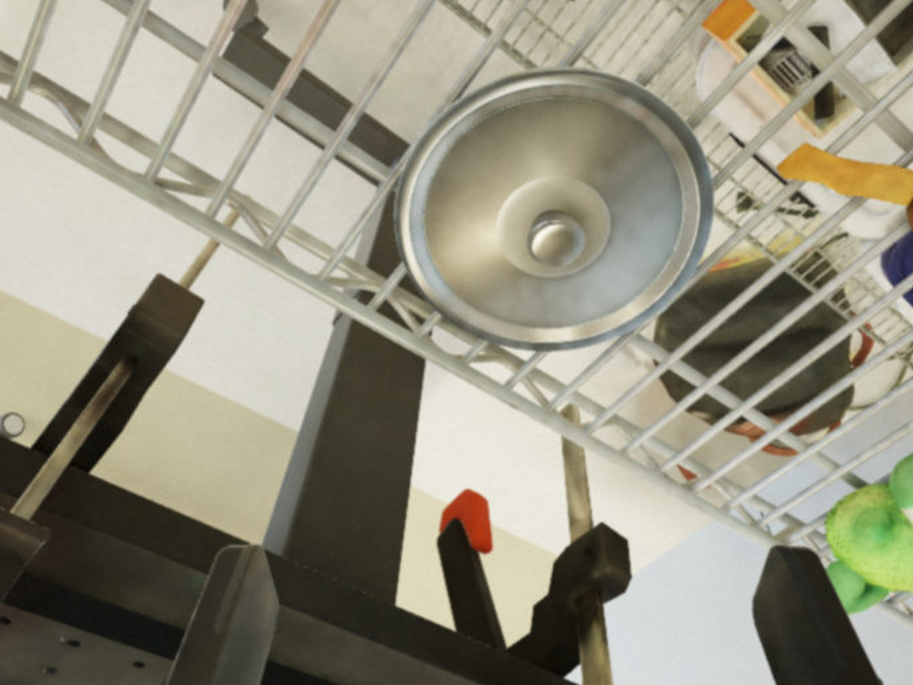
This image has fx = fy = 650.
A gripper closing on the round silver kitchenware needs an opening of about ten centimetres.
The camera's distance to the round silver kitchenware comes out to twenty centimetres.
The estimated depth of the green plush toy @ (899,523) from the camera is twenty-five centimetres.
